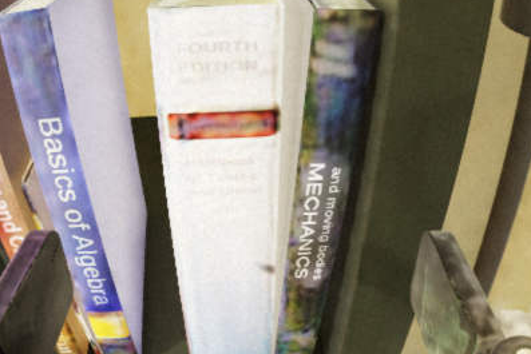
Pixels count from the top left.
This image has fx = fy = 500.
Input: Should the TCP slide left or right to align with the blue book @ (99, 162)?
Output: left
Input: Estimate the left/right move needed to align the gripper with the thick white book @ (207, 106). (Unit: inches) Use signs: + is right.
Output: -0.6
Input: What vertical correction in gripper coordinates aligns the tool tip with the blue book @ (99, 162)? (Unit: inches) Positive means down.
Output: 1.7
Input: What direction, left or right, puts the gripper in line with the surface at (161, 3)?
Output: left
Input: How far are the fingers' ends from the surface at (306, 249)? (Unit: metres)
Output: 0.116
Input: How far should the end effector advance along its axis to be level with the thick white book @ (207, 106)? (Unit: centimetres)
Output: 8.4
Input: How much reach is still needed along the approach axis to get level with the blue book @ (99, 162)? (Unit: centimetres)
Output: 12.8
